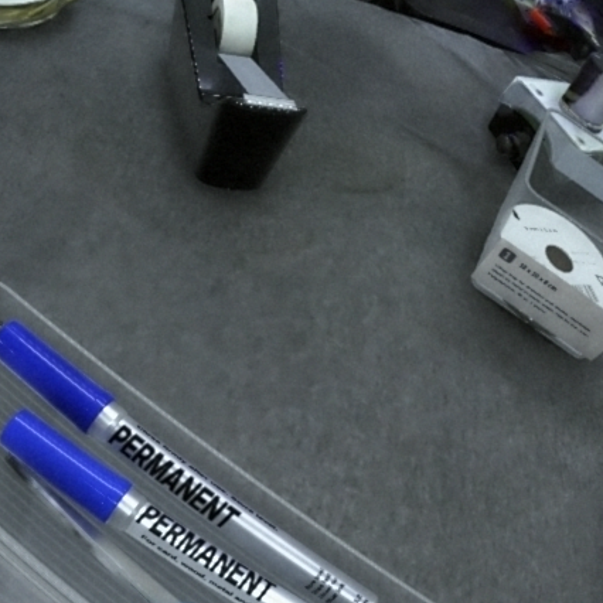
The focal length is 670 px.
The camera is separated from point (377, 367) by 312 millimetres.
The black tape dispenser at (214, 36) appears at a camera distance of 346 millimetres.
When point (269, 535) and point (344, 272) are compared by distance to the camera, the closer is point (269, 535).
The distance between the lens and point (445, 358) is 329 millimetres.
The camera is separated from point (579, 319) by 337 millimetres.
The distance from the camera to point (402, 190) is 397 millimetres.
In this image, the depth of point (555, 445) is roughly 322 millimetres.
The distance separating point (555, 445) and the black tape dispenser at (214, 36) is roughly 280 millimetres.
